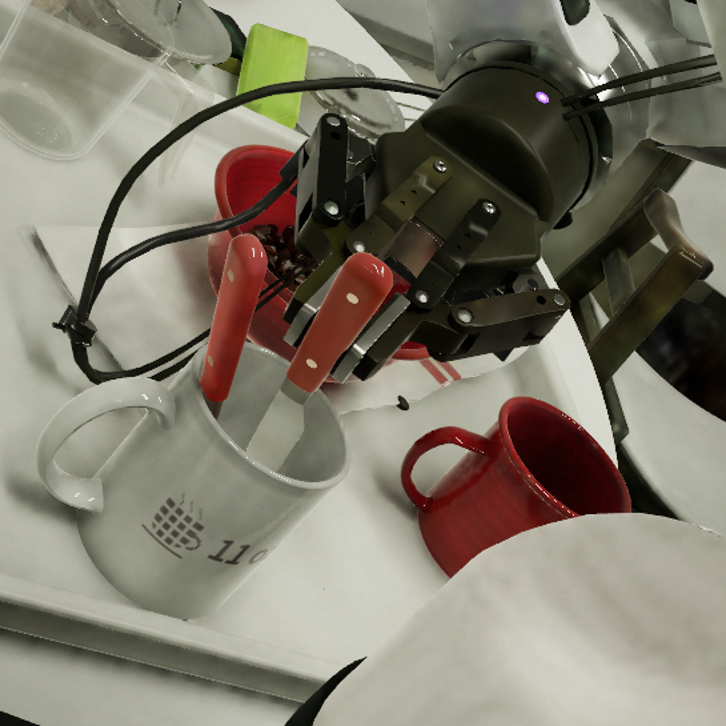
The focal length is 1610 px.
- what is distance between the surface at (1, 390) and the surface at (484, 404)
[A] 194mm
[B] 369mm
[C] 702mm
- [B]
- what is distance between the knife @ (284, 413) and the red-handled utensil @ (245, 292)
[A] 119mm
[B] 209mm
[C] 67mm
[D] 367mm
- [C]
- what is distance between the surface at (653, 112) and the clear cup @ (61, 64)
[A] 463mm
[B] 309mm
[C] 207mm
[D] 138mm
- [B]
- what is distance between the surface at (621, 89) and the surface at (656, 681)
[A] 517mm
[B] 1132mm
- [A]
